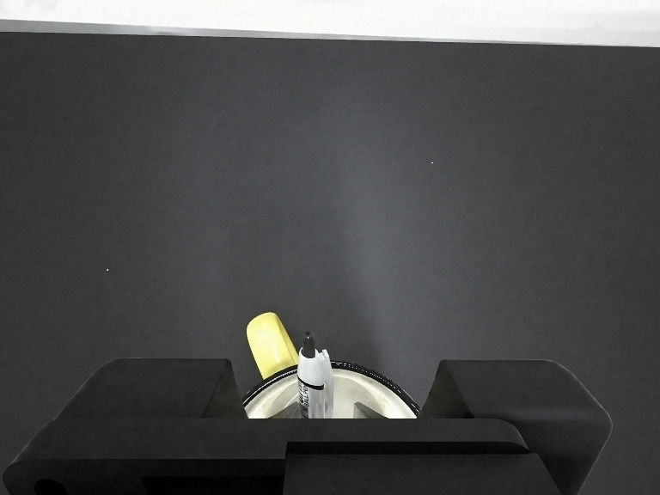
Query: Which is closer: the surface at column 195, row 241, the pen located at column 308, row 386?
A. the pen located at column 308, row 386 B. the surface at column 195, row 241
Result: A
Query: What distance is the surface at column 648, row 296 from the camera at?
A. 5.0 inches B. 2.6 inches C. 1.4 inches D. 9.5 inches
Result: D
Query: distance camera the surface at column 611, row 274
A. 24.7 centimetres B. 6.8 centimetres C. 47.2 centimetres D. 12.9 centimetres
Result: A
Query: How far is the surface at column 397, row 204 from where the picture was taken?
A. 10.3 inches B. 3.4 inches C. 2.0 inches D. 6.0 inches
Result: A
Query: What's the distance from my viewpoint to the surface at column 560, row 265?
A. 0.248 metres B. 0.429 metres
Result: A
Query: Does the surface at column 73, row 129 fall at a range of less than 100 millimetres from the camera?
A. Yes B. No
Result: B
